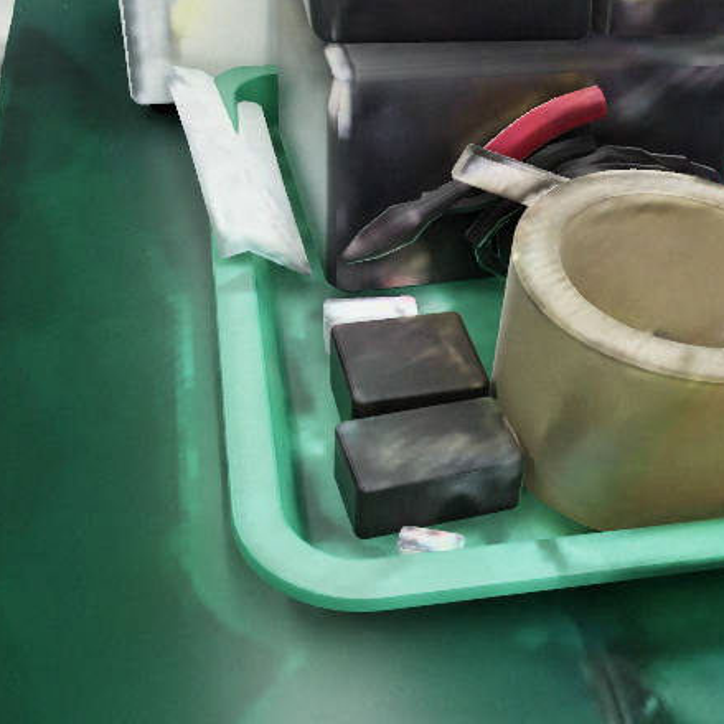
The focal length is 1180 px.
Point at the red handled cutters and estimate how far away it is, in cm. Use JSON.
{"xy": [558, 119], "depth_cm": 35.5}
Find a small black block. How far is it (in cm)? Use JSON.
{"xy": [482, 454], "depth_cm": 31.2}
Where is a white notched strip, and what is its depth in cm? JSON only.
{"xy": [263, 226], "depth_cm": 38.2}
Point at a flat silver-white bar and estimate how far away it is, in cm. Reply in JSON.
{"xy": [510, 180], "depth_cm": 34.6}
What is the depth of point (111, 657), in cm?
27.9
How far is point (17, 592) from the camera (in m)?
0.29
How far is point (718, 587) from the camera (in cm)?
31.3
